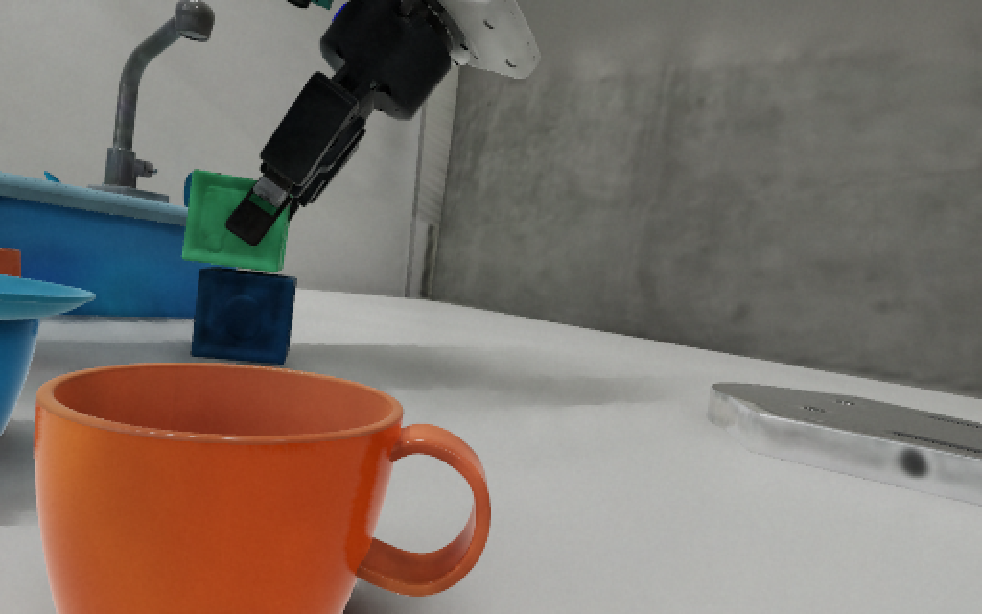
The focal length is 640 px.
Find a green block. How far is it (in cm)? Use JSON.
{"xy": [219, 244], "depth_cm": 37.5}
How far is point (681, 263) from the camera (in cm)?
111.9
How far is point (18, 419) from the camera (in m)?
0.221
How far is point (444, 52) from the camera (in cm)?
40.2
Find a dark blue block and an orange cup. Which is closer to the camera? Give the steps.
Dark blue block: at (252, 311), depth ≈ 38.9 cm
Orange cup: at (234, 453), depth ≈ 8.5 cm
Comparison: 8.5 < 38.9
Answer: orange cup
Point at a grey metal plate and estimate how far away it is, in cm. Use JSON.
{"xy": [758, 409], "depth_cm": 33.4}
